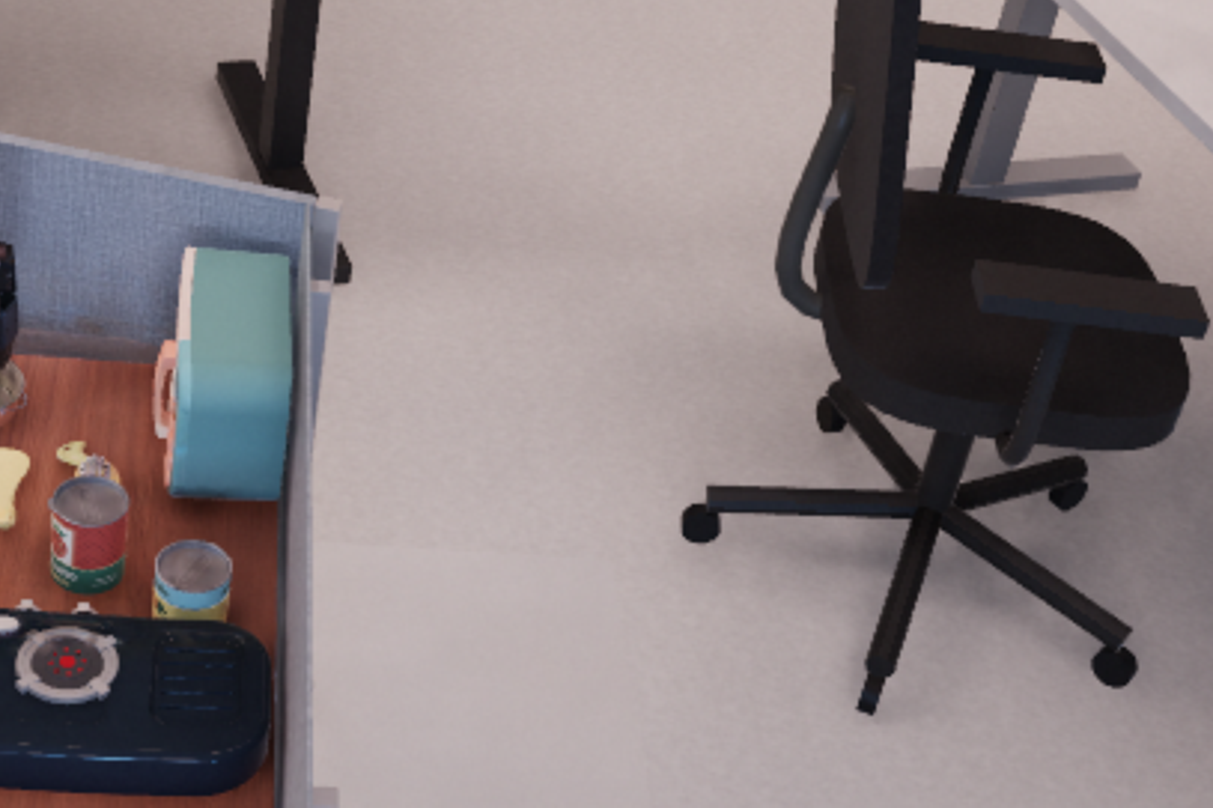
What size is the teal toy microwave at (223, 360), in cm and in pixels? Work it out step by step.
Real size ≈ 24.2 cm
Opposite edges: (223, 251), (223, 500)
Apparent size = 500 - 251 = 249 px
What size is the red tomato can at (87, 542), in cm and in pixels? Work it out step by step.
Real size ≈ 10.5 cm
Opposite edges: (87, 474), (87, 596)
Apparent size = 596 - 474 = 122 px
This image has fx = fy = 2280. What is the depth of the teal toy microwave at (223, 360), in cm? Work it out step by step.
Distance from the camera = focal length · real size / apparent size = 2280 · 24.2 / 249 = 221.6 cm
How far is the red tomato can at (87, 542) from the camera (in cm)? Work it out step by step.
Distance from the camera = focal length · real size / apparent size = 2280 · 10.5 / 122 = 196.2 cm
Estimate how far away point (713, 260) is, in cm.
382.7
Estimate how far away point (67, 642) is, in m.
1.864
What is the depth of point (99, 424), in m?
2.165
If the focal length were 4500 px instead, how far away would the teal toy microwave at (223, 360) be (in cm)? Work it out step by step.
Distance from the camera = focal length · real size / apparent size = 4500 · 24.2 / 249 = 437.3 cm
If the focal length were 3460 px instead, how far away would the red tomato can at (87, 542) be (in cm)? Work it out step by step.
Distance from the camera = focal length · real size / apparent size = 3460 · 10.5 / 122 = 297.8 cm
